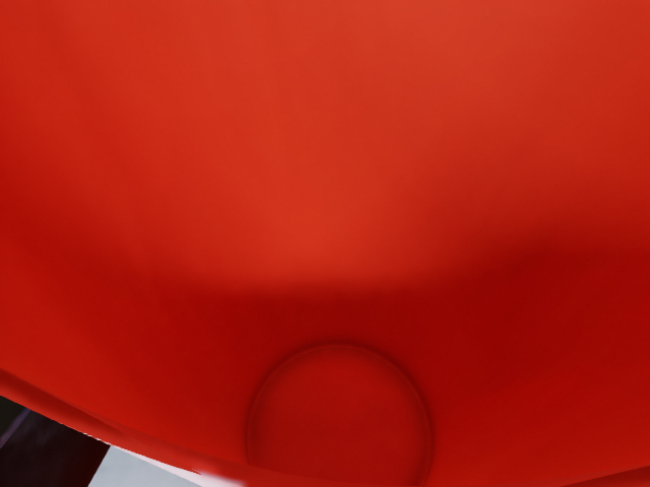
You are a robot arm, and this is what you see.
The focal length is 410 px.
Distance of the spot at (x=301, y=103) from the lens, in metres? Around 0.09 m.
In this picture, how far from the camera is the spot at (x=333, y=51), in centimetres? Around 8 cm.
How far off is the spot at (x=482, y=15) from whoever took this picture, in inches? Around 3 in.
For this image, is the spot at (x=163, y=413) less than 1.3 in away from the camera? No.
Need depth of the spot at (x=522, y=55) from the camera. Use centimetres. Around 7 cm.
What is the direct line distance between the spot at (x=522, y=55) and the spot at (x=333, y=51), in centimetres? Around 3 cm.
